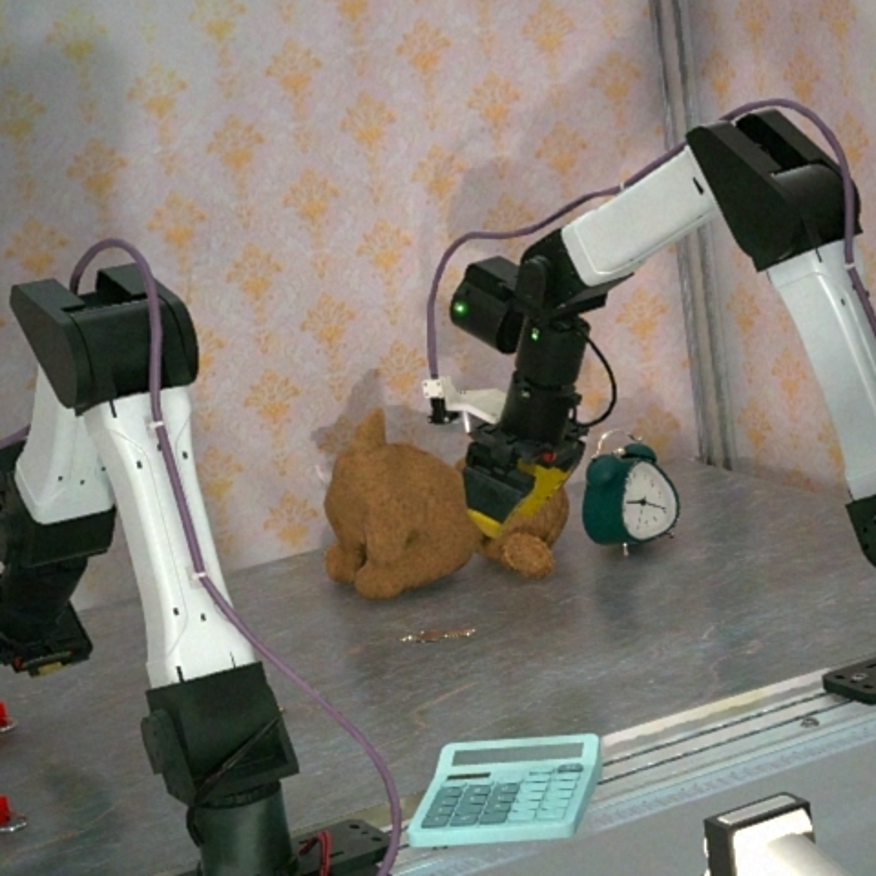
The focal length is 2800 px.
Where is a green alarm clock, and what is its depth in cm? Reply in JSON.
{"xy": [623, 497], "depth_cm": 260.6}
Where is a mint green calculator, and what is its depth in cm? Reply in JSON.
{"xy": [466, 789], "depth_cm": 200.3}
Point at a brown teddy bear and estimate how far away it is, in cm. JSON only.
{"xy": [398, 546], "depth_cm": 255.2}
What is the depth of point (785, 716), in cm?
214.1
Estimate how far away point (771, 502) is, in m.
2.758
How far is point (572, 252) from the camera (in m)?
2.319
